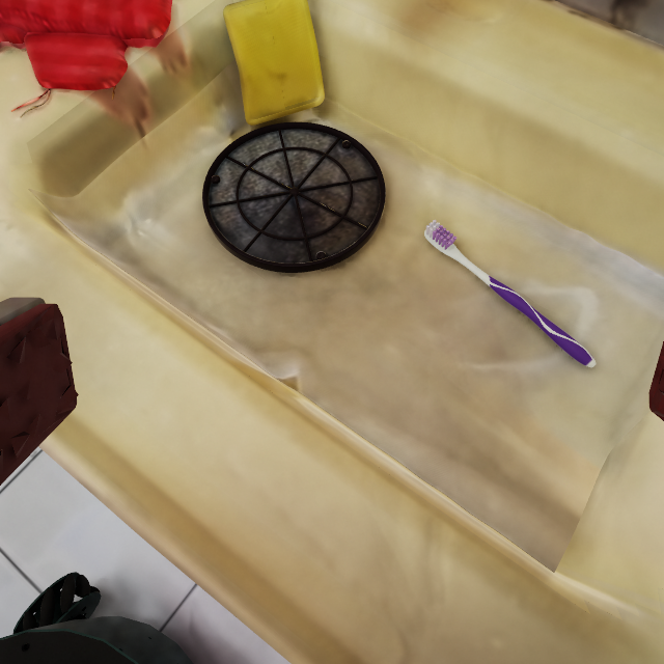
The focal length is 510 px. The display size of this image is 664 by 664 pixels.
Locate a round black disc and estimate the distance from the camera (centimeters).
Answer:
(255, 180), 48.5 centimeters

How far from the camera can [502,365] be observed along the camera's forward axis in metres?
0.41

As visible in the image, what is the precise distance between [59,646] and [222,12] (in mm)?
873

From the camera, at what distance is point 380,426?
34.5 cm

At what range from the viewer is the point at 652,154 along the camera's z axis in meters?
0.39

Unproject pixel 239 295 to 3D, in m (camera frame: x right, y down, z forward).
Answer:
(-0.081, -0.032, 0.440)

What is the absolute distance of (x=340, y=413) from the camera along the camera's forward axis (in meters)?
0.35

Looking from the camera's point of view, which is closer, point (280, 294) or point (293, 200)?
point (280, 294)

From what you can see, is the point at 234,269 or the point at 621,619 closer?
the point at 621,619

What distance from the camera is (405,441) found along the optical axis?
0.34 meters

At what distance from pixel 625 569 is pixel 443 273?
0.26 meters

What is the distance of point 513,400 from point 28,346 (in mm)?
377

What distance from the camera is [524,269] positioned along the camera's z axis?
1.494 ft

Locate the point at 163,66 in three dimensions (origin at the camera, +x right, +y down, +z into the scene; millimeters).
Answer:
(-150, -235, 450)

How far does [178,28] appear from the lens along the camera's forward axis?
45.0cm

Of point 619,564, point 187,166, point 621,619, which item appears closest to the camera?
point 621,619

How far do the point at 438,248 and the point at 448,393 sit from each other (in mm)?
145

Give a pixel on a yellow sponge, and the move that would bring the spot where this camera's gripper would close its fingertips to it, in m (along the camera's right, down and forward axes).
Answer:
(281, 80), offset (-0.054, -0.248, 0.415)

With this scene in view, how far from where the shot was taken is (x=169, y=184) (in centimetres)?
49.0
